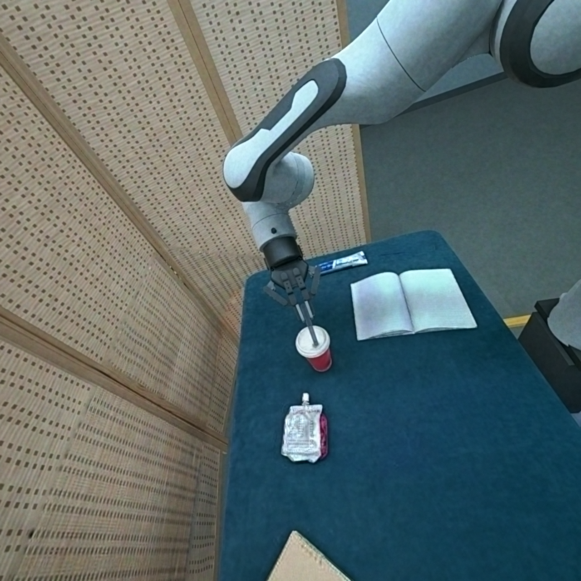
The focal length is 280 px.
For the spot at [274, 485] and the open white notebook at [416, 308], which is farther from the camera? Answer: The open white notebook at [416, 308].
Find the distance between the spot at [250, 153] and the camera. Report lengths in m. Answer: 0.442 meters.
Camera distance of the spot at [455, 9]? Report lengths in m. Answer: 0.292 meters.
